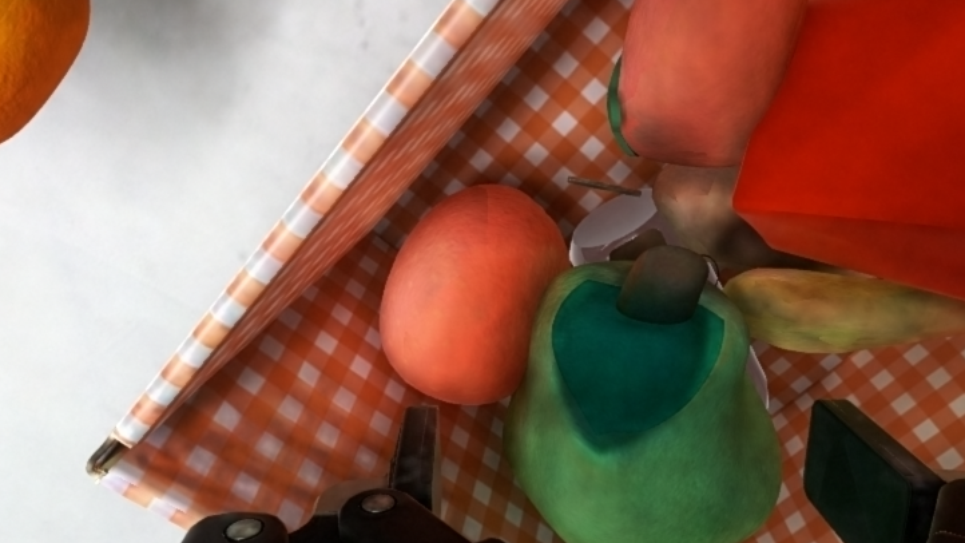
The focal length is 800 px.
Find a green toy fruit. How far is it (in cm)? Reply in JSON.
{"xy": [688, 468], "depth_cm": 16.7}
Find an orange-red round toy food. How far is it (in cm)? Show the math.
Position in the image: (435, 284)
Endpoints: (425, 394), (515, 188)
Apparent size = √((515 - 425)² + (394 - 188)²) = 225 px
Actual size ≈ 5.4 cm
Distance = focal length · actual size / apparent size = 800 · 5.4 / 225 = 19.2 cm
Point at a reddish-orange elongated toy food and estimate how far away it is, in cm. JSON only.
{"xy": [711, 56], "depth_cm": 14.9}
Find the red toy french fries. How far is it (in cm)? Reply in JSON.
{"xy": [876, 165], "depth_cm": 13.7}
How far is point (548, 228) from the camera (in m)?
0.188
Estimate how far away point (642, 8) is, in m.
0.157
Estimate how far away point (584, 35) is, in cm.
19.7
